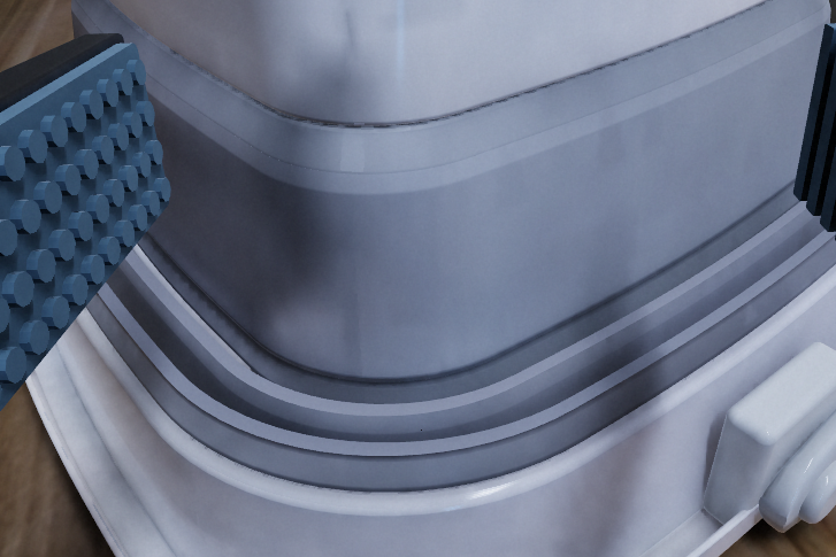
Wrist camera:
What two moves in the plane normal to the approach direction would put the TCP in line with the spot at x=659, y=531 (mm)? Format: JSON Use signs: + is right and up. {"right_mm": 39, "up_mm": -94}
What two moves in the plane normal to the approach direction would put the TCP in line with the spot at x=446, y=147 (mm)? Format: JSON Use signs: + is right and up. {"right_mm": -4, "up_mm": -12}
Robot, how far forward along the gripper's axis is the spot at x=446, y=147 from your fingertips (mm)? Format: JSON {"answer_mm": 8}
remaining fingertip advance to the spot at x=659, y=531 (mm)? Format: JSON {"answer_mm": 7}
